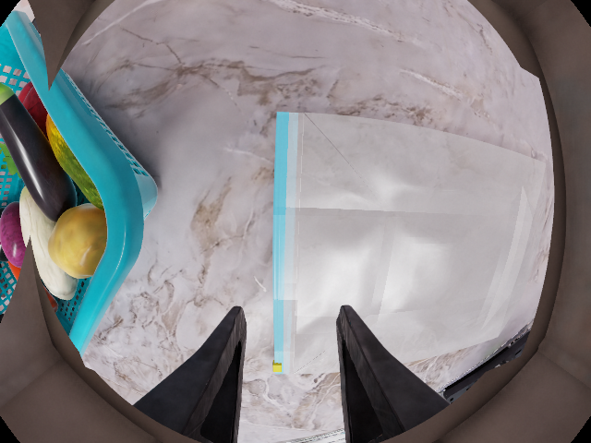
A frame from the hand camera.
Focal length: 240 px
200 mm forward along the gripper axis — would that still leave it short of the clear zip top bag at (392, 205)? True or false? -> false
Along the direction of approach, how far does the spot at (412, 57) lie ahead of the tips (millimeters)? -> 144 mm
Please give the three-axis offset from the jaws to the spot at (108, 211). [millimeters] -> left by 75 mm, up by 51 mm, forward by 7 mm
Which way should you move, and how far in each direction, so you point directly at the clear zip top bag (millimeters)? -> right by 75 mm, up by 11 mm
How far is the spot at (200, 245) in front of your fingers, counting only the gripper's forward direction (millimeters)? -> 95 mm
What's the image-vertical offset of the spot at (412, 57) from the gripper's line in the wrist camera (millimeters)? -> up by 128 mm
